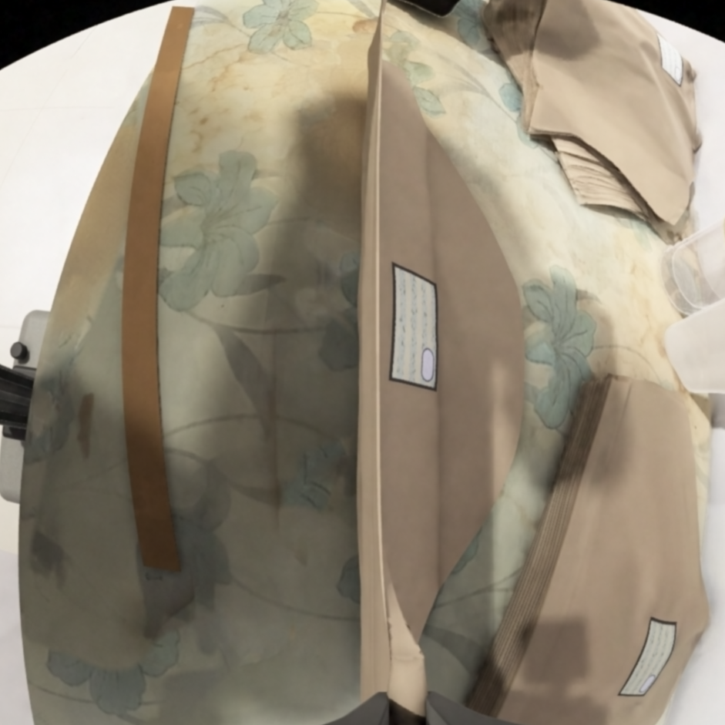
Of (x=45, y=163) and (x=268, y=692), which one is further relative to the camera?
(x=45, y=163)

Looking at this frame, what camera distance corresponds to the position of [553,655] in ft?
0.792

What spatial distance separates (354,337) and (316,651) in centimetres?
21.5

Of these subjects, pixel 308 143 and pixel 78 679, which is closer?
pixel 78 679

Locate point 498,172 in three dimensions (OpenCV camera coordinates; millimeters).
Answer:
(120, -175, 364)

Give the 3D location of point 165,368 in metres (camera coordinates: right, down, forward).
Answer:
(-0.127, 0.002, 0.266)

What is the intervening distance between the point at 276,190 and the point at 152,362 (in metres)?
0.151

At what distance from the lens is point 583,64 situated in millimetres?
370

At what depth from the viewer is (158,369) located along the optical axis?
0.265m

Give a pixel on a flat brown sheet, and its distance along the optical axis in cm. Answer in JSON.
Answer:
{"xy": [408, 538], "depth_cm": 26.1}

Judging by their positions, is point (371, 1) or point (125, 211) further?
point (371, 1)

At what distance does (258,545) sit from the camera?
0.257m

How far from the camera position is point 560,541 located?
27.1 cm

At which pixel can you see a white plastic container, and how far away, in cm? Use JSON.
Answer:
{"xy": [693, 344], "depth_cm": 33.6}

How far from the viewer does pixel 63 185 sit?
113.5cm

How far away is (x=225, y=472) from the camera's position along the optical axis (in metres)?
0.262

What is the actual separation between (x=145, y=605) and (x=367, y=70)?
0.468m

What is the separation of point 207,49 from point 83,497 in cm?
38.4

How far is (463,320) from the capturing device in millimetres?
317

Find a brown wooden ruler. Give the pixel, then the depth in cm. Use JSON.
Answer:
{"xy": [149, 511], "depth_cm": 24.3}
